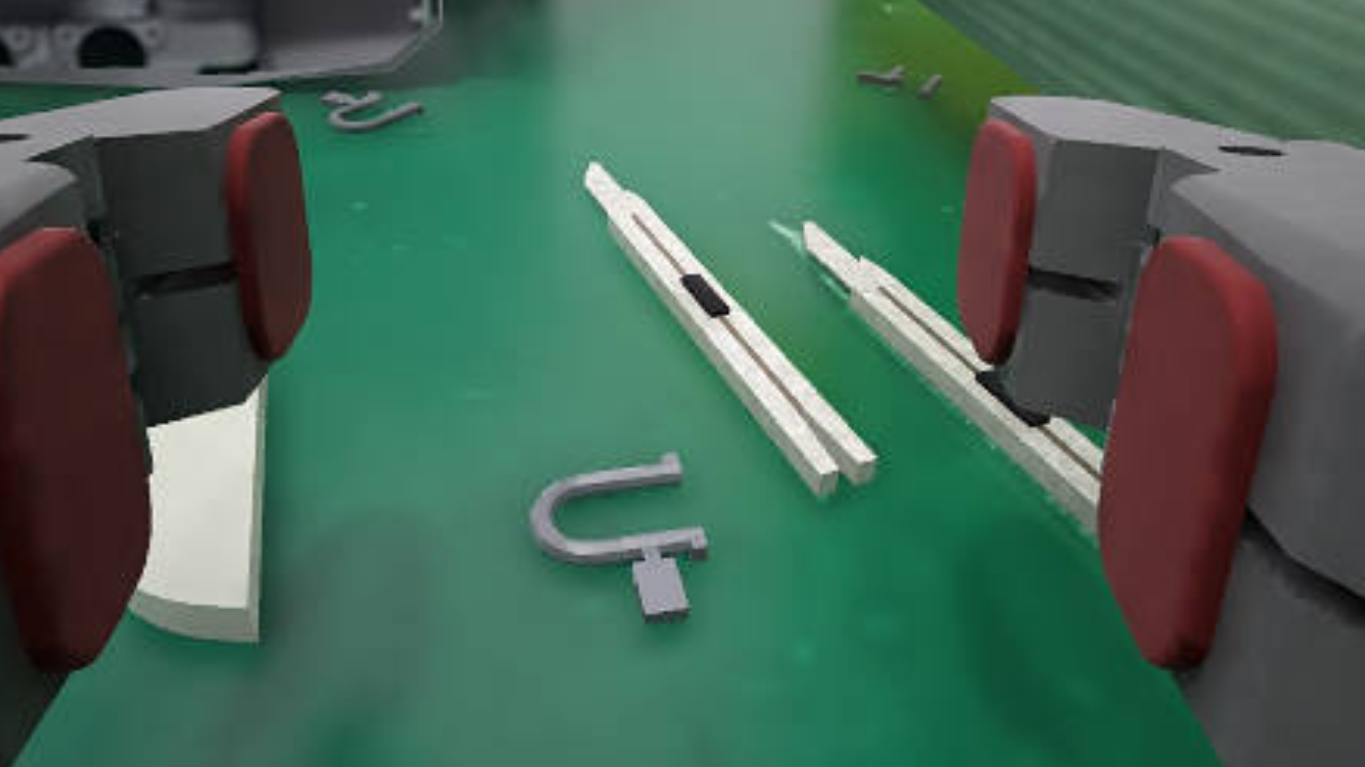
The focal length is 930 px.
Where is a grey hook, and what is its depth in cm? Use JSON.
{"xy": [662, 606], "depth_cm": 16.5}
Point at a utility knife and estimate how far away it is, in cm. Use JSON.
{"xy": [724, 319], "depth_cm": 24.1}
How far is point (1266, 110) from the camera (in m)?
0.194
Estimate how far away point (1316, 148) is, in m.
0.093
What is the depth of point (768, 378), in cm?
22.0
